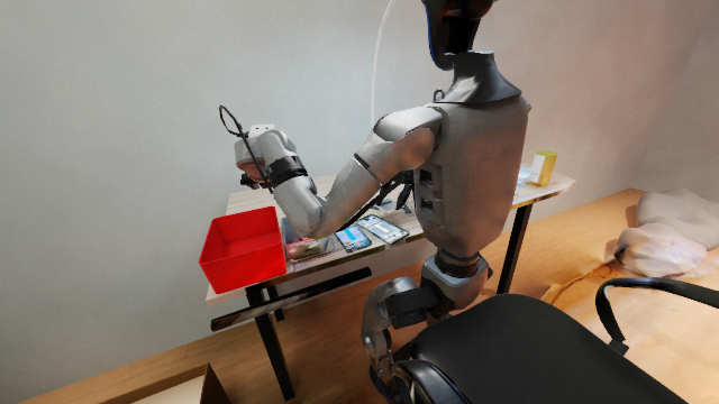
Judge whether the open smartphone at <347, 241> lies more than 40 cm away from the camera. yes
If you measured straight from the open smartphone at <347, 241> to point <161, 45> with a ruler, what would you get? about 88 cm
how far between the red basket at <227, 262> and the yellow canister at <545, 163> about 103 cm
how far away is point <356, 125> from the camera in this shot about 112 cm
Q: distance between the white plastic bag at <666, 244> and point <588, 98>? about 104 cm
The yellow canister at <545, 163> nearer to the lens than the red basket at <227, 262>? no
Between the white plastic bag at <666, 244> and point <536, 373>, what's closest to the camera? point <536, 373>
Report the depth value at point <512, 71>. about 135 cm
